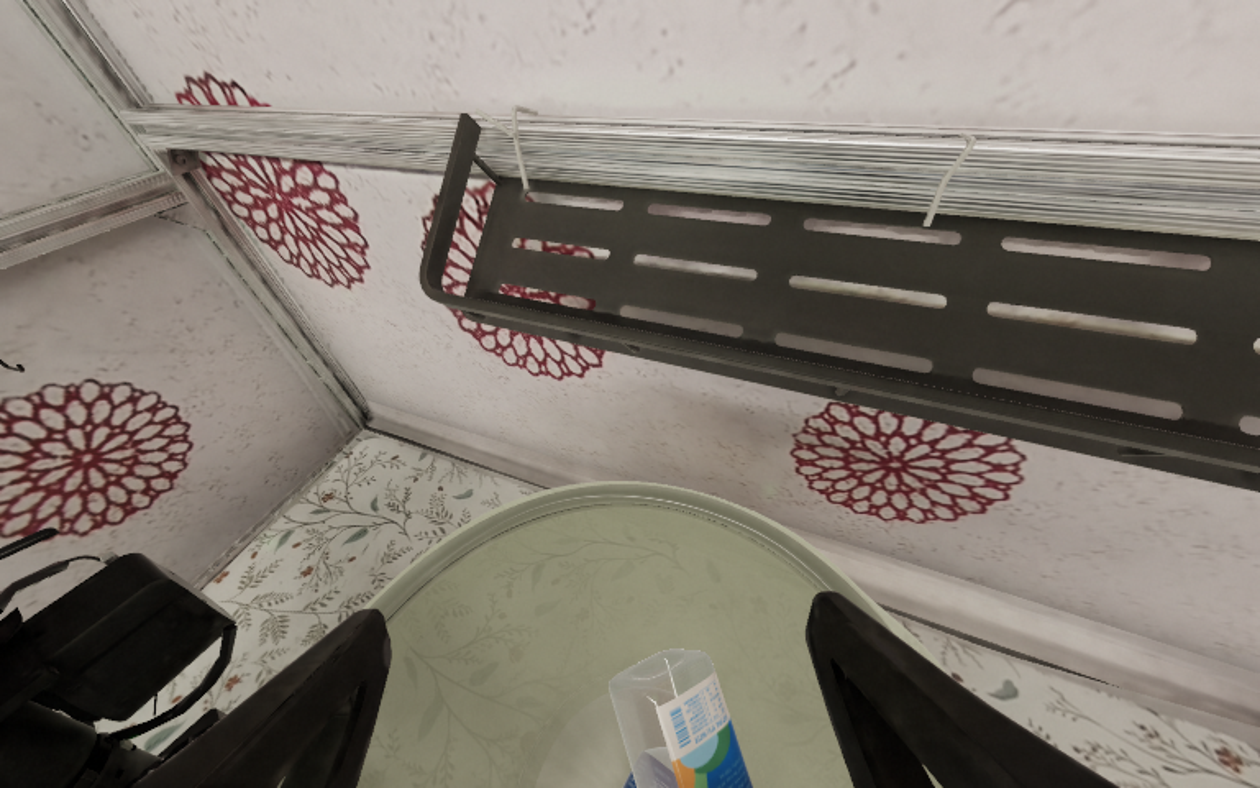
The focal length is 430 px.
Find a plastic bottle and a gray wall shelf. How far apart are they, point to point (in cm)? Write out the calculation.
Plastic bottle: at (689, 708), depth ≈ 26.4 cm
Gray wall shelf: at (1183, 375), depth ≈ 17.8 cm
Offset across the image ≈ 27.7 cm
Depth offset = 26.4 − 17.8 = 8.6 cm
Distance = √(offset across the image² + depth offset²) = √(27.7² + 8.6²) = 29.0 cm
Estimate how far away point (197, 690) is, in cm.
26.2
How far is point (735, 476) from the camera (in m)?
0.477
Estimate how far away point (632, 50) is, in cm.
24.1
